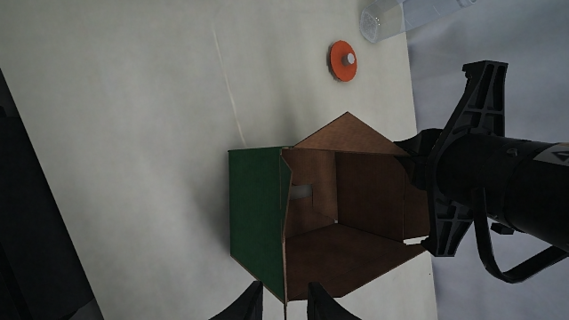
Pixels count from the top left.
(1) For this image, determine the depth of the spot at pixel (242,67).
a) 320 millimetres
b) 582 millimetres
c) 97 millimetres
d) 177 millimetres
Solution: a)
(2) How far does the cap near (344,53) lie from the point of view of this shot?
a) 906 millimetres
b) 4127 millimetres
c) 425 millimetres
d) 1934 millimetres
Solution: c)
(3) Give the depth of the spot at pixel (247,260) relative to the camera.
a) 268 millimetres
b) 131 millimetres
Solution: a)
